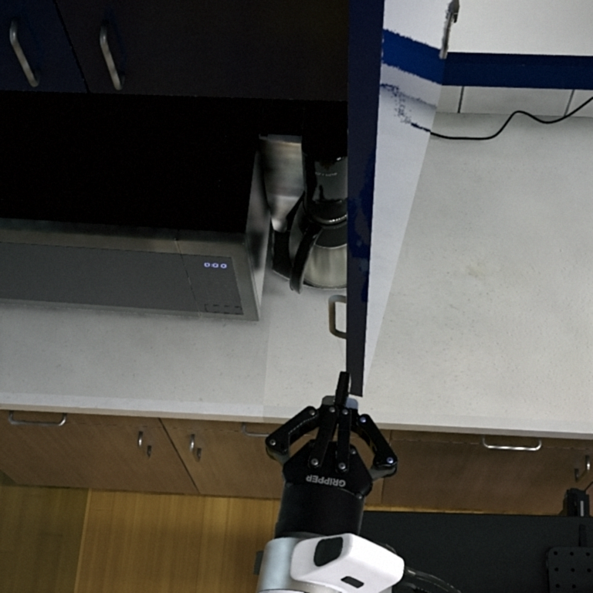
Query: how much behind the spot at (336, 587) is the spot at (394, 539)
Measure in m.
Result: 0.82
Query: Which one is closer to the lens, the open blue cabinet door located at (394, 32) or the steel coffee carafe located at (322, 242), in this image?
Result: open blue cabinet door
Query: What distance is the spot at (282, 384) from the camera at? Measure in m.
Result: 1.82
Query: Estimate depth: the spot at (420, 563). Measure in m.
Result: 1.69
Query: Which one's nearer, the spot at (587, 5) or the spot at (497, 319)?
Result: spot at (587, 5)
